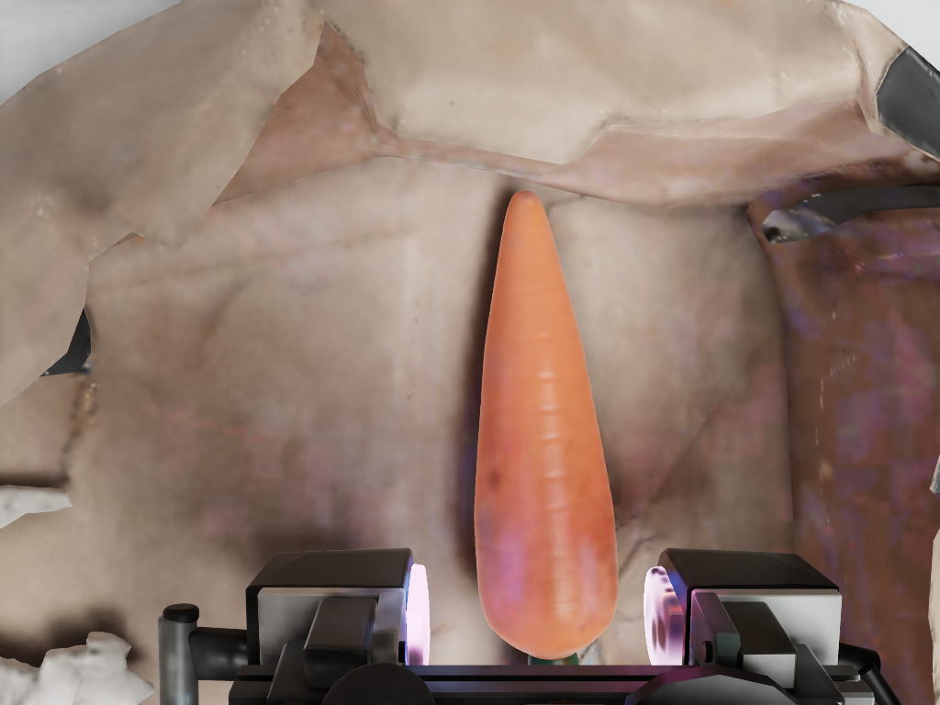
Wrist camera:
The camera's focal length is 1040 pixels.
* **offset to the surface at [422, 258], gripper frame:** left: 0.9 inches / up: 2.6 inches / forward: 0.8 inches
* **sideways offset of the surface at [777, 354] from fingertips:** right: 2.3 inches
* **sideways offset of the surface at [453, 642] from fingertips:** left: 0.7 inches
